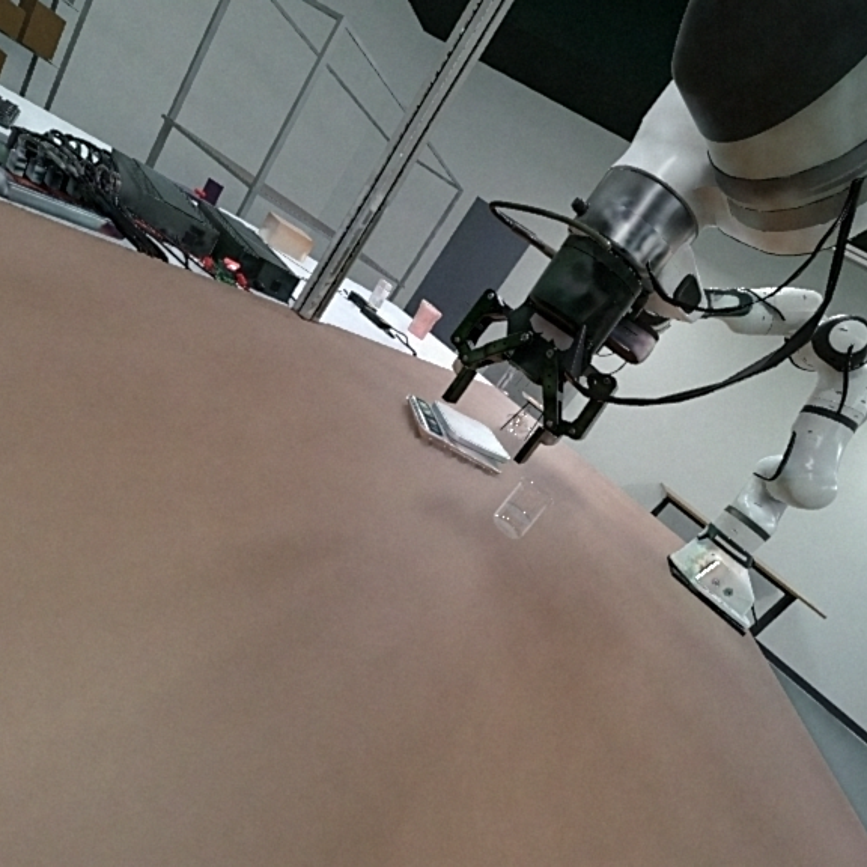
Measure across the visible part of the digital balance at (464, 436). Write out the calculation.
True span ≈ 20.2 cm
Opposite edges: (411, 409), (510, 459)
Span in the image = √((510 − 411)² + (459 − 409)²) = 111 px
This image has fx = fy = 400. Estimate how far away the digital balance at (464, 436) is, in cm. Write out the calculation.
Distance from the camera = focal length × true span ÷ span in the image = 400 × 20.2 ÷ 111 = 72.8 cm
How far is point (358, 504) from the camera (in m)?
0.395
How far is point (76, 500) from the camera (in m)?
0.224
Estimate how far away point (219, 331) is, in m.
0.518
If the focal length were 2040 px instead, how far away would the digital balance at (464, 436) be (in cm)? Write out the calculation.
Distance from the camera = focal length × true span ÷ span in the image = 2040 × 20.2 ÷ 111 = 371.2 cm
